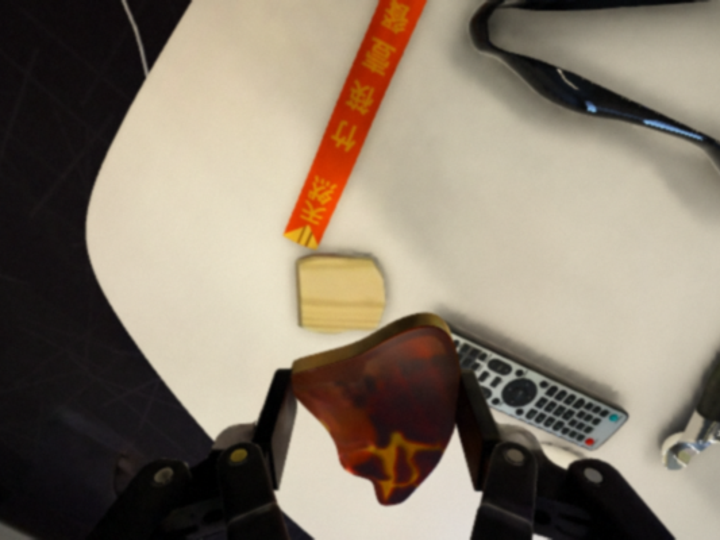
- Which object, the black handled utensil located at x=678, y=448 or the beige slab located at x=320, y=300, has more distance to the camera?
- the black handled utensil
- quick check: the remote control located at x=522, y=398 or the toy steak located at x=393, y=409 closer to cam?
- the toy steak
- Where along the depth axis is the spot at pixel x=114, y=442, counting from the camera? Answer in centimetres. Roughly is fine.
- 137 centimeters
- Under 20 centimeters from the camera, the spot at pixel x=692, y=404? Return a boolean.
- false
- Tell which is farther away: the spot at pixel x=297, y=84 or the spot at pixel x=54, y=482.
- the spot at pixel x=54, y=482
